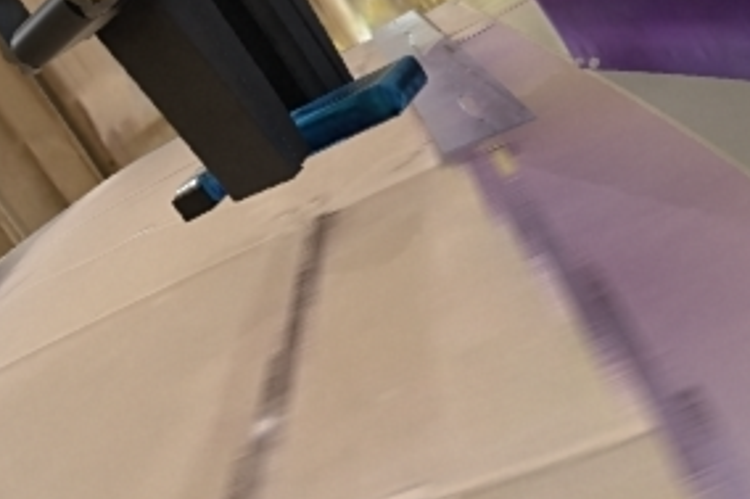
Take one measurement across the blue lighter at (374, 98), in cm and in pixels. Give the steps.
Actual size ≈ 3.4 cm
Opposite edges: (303, 134), (424, 74)
Apparent size = sqrt((424 - 303)^2 + (134 - 74)^2) = 135 px
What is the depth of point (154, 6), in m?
0.149
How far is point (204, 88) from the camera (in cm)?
16.2
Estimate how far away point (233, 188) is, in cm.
18.4
